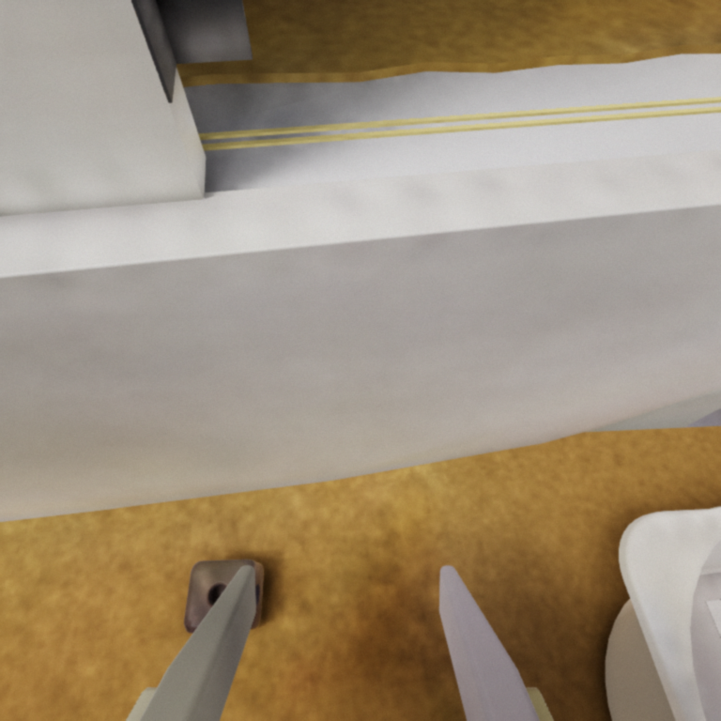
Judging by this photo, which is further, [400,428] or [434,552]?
[434,552]

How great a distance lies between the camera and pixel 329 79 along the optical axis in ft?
0.407

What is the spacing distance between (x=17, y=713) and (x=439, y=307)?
0.327 meters

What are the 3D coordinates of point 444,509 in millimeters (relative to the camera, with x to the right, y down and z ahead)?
(57, 101, 299)

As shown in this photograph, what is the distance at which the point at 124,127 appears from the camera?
82mm

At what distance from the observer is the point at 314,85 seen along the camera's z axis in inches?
4.86

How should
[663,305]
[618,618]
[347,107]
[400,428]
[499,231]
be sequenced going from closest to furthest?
1. [499,231]
2. [347,107]
3. [663,305]
4. [400,428]
5. [618,618]

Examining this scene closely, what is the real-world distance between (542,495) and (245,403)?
0.757 ft

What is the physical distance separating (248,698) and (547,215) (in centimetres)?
29.1

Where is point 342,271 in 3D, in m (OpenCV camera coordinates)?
(-0.004, -0.020, 0.101)

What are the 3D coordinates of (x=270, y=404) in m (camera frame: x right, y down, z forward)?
(-0.034, 0.017, 0.168)

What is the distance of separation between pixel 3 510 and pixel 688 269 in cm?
35.5

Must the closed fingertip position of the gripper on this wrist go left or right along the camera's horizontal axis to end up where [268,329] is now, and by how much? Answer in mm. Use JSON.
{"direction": "left", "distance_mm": 20}

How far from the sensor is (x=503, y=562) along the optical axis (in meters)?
0.284

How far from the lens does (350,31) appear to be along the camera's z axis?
13.4 centimetres

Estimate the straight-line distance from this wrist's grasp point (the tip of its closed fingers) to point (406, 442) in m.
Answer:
0.102

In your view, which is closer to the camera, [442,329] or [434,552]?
[442,329]

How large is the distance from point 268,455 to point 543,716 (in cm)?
16.3

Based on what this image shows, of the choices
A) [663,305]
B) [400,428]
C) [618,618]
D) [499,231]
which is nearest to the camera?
[499,231]

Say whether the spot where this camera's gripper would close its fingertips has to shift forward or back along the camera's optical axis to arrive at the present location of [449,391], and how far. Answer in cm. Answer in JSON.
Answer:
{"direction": "forward", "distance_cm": 2.8}

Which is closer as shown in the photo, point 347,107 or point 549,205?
point 549,205

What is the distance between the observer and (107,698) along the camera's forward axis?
0.251m

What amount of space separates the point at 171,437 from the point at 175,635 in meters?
0.158

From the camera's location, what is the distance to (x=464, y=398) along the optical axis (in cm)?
19.4

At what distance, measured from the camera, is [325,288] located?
10.6 cm

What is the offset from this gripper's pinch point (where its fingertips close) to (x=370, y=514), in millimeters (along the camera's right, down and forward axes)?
(11, 24, 143)

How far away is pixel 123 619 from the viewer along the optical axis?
27.0 centimetres
